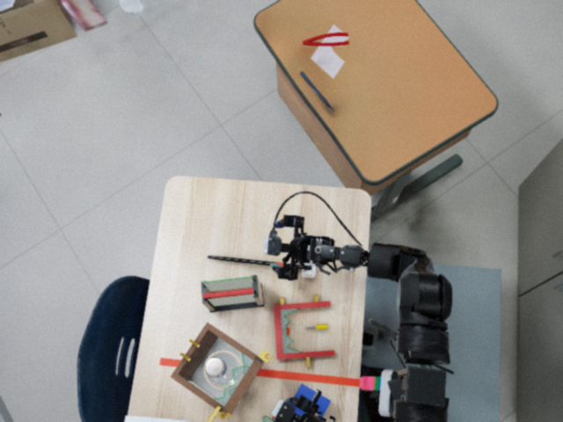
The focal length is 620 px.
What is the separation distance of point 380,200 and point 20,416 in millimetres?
1585

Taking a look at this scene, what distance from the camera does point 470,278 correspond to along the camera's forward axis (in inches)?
86.04

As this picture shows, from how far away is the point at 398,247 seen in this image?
4.715 feet

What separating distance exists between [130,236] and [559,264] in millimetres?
1606

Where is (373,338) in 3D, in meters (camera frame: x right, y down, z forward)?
(0.319, 0.441, 2.143)

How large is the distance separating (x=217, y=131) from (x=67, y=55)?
80.6 centimetres

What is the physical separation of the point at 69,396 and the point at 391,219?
143.3 centimetres

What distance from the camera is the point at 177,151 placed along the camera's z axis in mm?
2643

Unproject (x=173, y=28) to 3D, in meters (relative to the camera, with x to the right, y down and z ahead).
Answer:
(-0.493, -0.836, 2.832)

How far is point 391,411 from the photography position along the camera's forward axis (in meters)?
1.21

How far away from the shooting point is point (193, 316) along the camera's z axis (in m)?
1.70

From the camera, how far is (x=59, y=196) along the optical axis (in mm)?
2610

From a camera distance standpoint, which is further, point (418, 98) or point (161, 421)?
point (418, 98)

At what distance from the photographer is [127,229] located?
2.55 metres

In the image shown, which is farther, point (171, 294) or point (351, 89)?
point (351, 89)

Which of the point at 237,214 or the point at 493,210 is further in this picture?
the point at 493,210

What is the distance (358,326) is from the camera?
5.472ft
